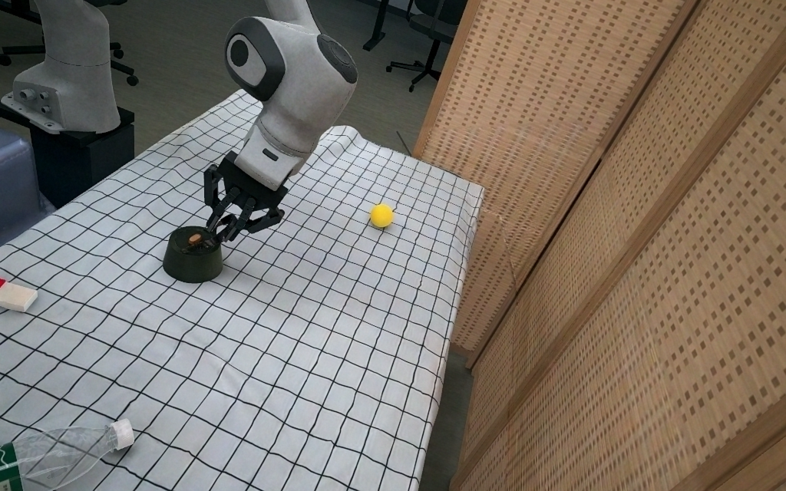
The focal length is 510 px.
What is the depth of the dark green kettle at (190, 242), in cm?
80.8
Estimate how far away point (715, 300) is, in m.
0.67
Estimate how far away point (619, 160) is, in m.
1.25
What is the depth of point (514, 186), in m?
1.49
